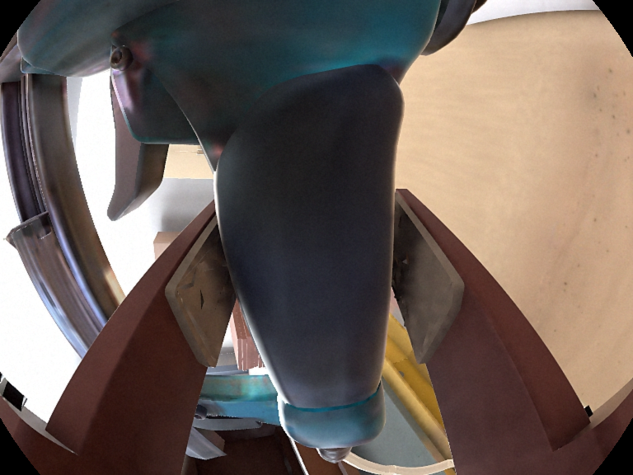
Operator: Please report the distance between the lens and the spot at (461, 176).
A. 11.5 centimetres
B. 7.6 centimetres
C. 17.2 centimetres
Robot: C
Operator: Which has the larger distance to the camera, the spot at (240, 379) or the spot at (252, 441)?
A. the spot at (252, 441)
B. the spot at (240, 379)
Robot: A
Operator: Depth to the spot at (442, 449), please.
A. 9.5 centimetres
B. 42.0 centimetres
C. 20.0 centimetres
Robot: C
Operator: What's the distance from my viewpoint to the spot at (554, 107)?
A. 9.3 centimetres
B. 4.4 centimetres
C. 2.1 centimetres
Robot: A
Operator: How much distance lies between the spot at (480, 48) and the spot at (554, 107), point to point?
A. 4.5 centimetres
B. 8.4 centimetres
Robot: B
